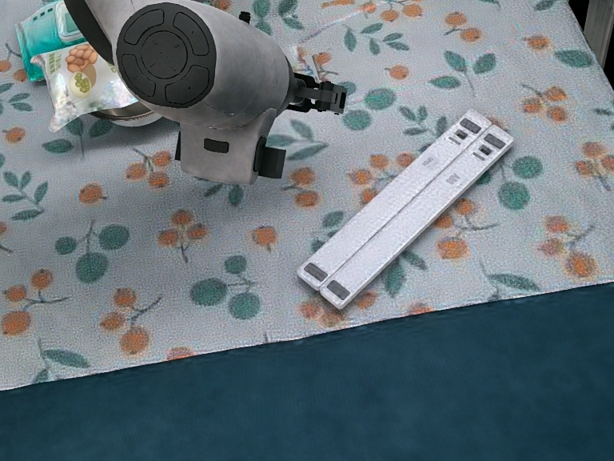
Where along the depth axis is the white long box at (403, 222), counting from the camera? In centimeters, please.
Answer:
around 97.7 cm
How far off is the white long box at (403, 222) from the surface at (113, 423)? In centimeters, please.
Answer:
around 33.7 cm
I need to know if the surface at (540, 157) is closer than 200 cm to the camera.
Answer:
yes
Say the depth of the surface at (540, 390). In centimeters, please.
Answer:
around 89.1 cm
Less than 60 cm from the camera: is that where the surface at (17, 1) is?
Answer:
no
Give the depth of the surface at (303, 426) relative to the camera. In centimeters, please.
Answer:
around 88.9 cm
